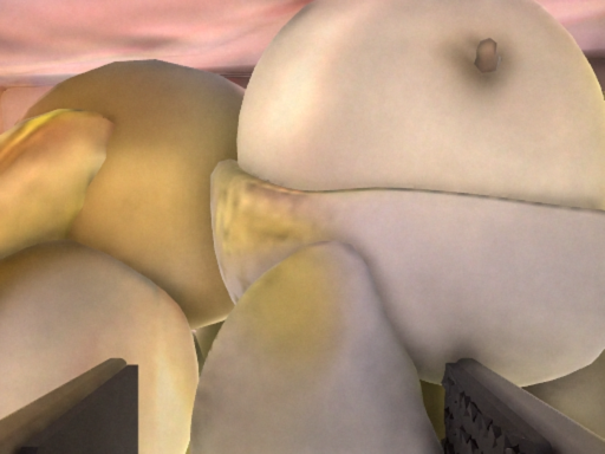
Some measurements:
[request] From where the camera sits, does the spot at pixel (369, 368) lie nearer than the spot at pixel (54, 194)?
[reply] Yep
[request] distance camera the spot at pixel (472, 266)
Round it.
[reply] Roughly 0.12 m
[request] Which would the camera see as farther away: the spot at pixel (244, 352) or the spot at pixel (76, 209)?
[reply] The spot at pixel (76, 209)
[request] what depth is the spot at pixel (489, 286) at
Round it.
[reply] Roughly 0.12 m
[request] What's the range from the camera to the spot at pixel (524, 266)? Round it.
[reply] Roughly 0.12 m
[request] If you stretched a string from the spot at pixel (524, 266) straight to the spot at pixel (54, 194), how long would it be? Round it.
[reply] Roughly 0.11 m
